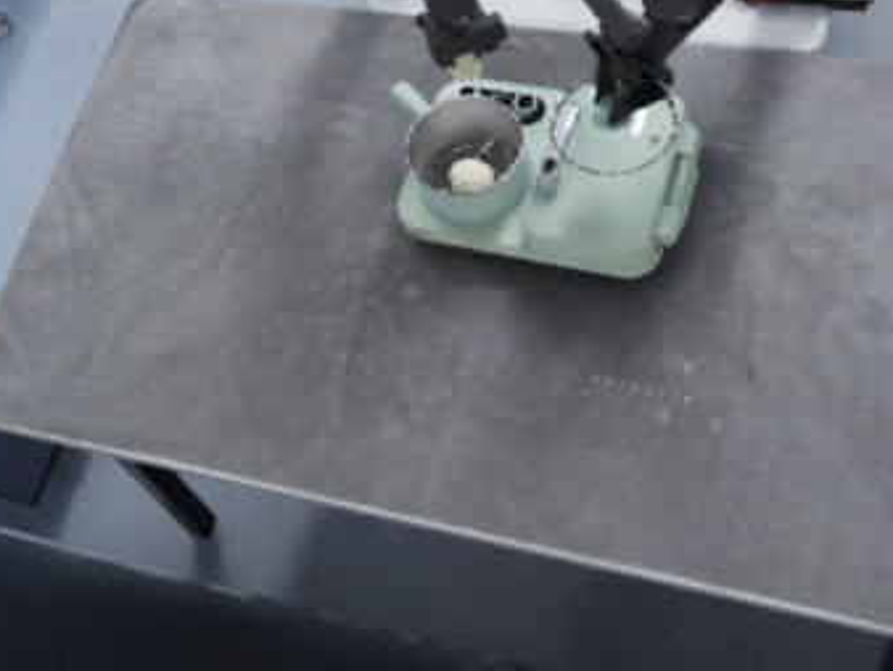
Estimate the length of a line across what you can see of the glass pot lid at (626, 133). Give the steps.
Physical size: about 15.1 cm
Edges: (552, 113), (670, 145)
Apparent size = sqrt((670 - 552)^2 + (145 - 113)^2) = 122 px
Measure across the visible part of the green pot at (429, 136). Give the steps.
Physical size: about 17.8 cm
Edges: (453, 97), (485, 224)
Apparent size = sqrt((485 - 453)^2 + (224 - 97)^2) = 131 px
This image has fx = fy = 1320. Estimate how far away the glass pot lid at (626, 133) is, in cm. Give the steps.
Depth = focal length * physical size / apparent size = 1320 * 15.1 / 122 = 163.4 cm
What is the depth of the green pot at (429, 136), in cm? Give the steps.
Depth = focal length * physical size / apparent size = 1320 * 17.8 / 131 = 179.4 cm
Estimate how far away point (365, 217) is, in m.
1.870
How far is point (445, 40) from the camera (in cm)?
153.2
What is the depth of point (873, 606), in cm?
143.6
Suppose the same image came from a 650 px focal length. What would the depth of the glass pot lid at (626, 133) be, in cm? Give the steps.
Depth = focal length * physical size / apparent size = 650 * 15.1 / 122 = 80.5 cm
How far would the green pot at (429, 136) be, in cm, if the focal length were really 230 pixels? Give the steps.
Depth = focal length * physical size / apparent size = 230 * 17.8 / 131 = 31.3 cm
